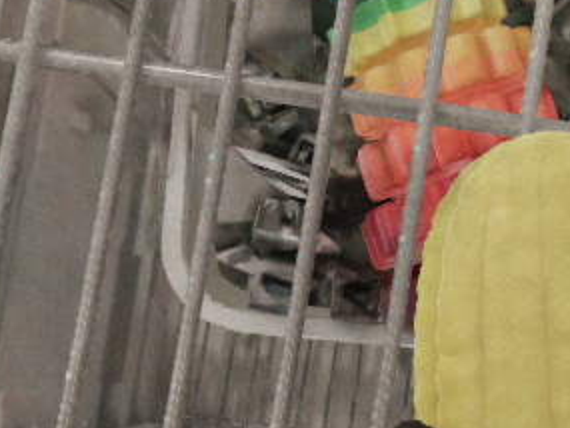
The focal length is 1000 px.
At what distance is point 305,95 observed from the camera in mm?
204

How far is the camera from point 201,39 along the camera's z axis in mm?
688

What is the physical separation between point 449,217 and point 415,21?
49.1cm

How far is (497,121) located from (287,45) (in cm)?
47.6

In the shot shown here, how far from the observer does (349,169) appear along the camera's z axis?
675 mm

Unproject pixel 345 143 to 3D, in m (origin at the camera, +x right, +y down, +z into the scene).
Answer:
(0.041, -0.048, 0.678)

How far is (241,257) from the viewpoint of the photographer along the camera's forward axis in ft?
2.15

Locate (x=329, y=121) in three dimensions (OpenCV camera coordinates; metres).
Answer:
(0.009, -0.018, 0.199)

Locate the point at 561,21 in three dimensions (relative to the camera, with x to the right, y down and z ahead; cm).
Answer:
(18.8, -13.3, 67.4)

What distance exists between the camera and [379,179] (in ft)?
1.95

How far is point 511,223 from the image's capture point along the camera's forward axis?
9.7cm

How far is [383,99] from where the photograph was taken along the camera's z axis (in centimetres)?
20.2

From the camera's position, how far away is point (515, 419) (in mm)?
93

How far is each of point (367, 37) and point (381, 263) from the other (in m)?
0.14

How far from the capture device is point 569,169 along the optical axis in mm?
98
